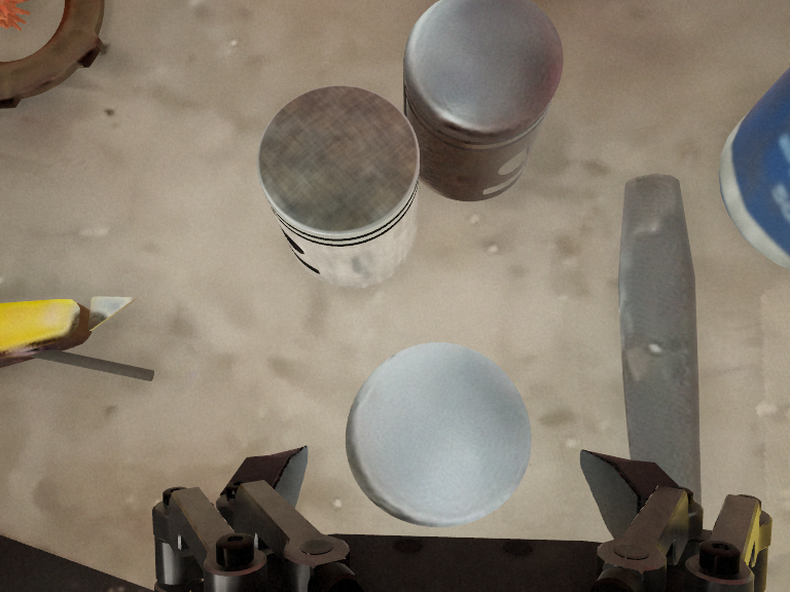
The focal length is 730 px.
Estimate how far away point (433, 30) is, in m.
0.27
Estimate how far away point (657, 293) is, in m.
0.28
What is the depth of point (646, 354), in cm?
27.4
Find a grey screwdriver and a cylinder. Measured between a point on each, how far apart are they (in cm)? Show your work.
Grey screwdriver: pixel (81, 360), depth ≈ 29.4 cm
Cylinder: pixel (330, 138), depth ≈ 24.7 cm
Gap across the image ≈ 13.2 cm
Depth gap = 29.4 - 24.7 = 4.7 cm
Distance = √(gap across the image² + depth gap²) = √(13.2² + 4.7²) = 14.0 cm
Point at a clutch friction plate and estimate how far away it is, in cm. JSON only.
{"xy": [43, 73], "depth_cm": 33.2}
